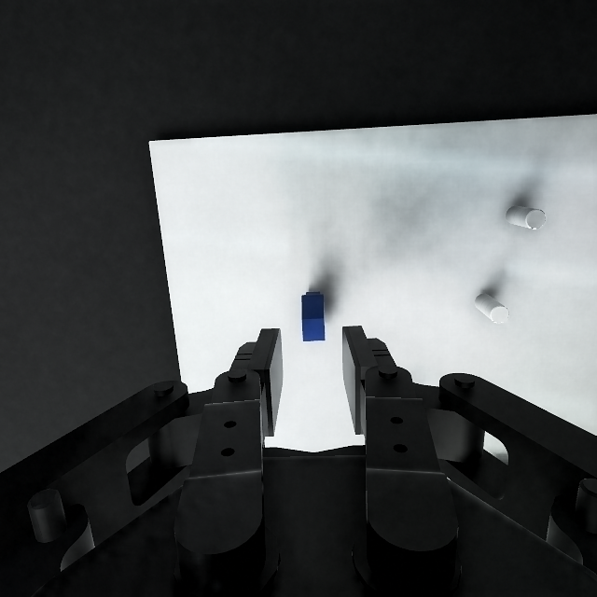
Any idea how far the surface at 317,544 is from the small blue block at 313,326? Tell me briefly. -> The distance from the surface at 317,544 to the small blue block at 313,326 is 11.3 centimeters.
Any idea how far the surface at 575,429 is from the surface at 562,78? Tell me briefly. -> The distance from the surface at 575,429 to the surface at 562,78 is 15.4 centimeters.
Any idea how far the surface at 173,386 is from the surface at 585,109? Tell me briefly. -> The distance from the surface at 173,386 to the surface at 585,109 is 19.3 centimeters.
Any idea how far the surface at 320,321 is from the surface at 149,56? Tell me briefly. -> The distance from the surface at 320,321 to the surface at 149,56 is 13.0 centimeters.
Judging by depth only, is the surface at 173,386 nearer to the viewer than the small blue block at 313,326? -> yes
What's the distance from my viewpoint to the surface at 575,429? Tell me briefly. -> The surface at 575,429 sits 8.9 centimeters from the camera.
